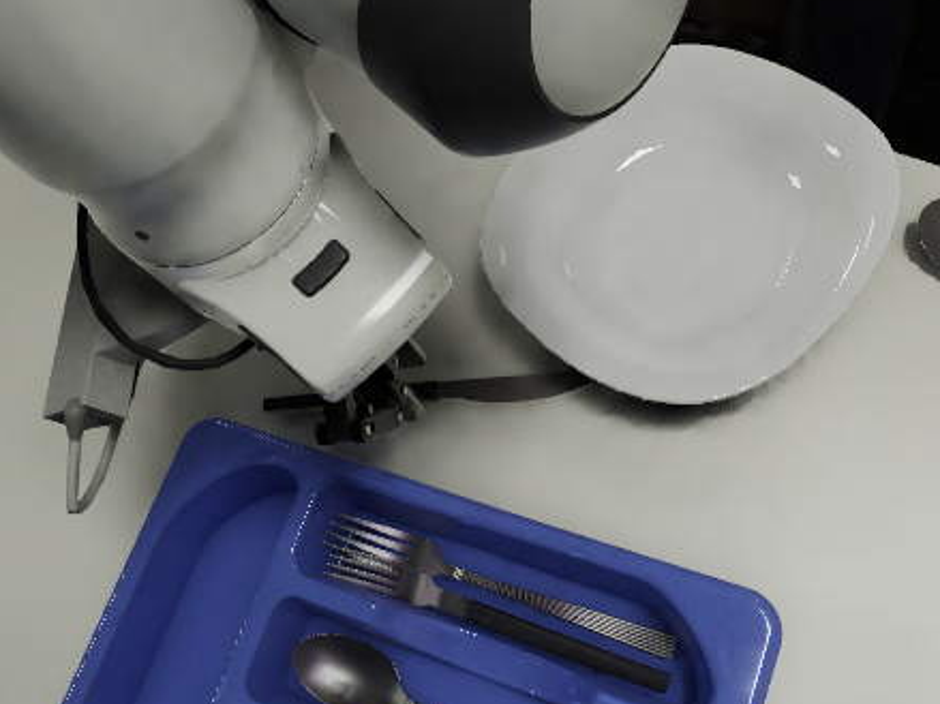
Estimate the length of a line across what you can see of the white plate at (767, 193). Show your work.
True span ~ 21.3 cm
Edge pixels: (558, 357), (827, 87)
Apparent span = sqrt((827 - 558)**2 + (357 - 87)**2) = 381 px
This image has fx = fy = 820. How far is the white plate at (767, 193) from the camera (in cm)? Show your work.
Distance from the camera = focal length * true span / apparent span = 820 * 21.3 / 381 = 45.8 cm
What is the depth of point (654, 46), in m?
0.211
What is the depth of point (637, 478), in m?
0.458
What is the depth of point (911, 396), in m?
0.435
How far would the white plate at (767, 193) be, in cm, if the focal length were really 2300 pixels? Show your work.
Distance from the camera = focal length * true span / apparent span = 2300 * 21.3 / 381 = 128.6 cm
